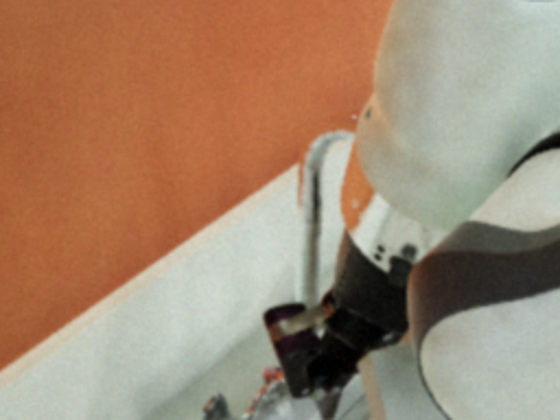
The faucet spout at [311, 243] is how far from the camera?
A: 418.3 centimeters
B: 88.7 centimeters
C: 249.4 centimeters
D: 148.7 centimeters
B
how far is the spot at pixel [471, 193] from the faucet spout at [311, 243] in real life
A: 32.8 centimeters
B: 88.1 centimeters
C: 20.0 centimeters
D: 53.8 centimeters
A
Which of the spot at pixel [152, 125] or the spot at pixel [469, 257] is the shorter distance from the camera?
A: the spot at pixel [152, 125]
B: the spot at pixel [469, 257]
B
